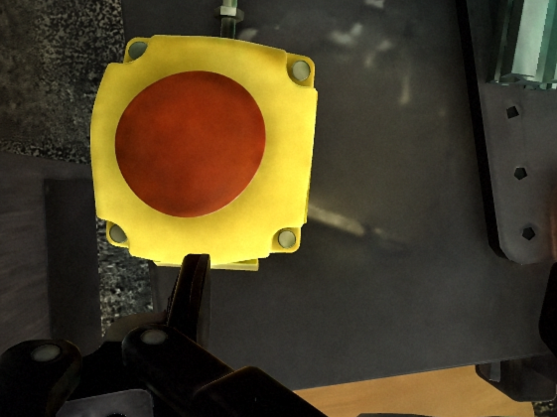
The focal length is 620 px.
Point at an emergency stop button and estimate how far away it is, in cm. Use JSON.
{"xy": [231, 198], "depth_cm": 17.0}
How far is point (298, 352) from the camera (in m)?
0.272
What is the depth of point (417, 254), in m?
0.270
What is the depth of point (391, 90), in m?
0.268
